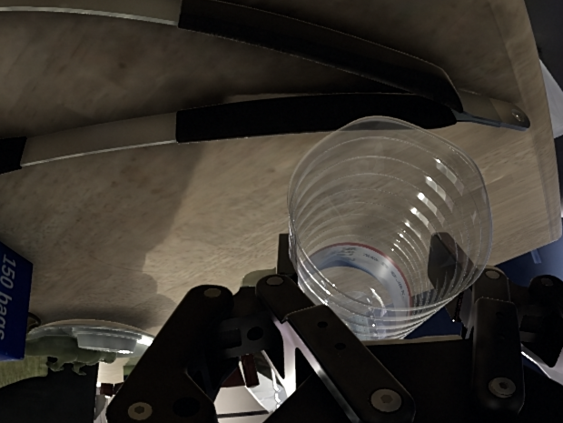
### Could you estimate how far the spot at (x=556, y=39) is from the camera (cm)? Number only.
115.7

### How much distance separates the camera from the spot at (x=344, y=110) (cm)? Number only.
16.4

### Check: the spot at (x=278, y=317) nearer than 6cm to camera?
No.

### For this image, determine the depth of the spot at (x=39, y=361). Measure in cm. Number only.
43.6

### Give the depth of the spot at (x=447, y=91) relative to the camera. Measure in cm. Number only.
15.2

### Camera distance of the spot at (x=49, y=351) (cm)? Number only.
38.4

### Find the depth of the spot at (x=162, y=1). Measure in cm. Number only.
11.6

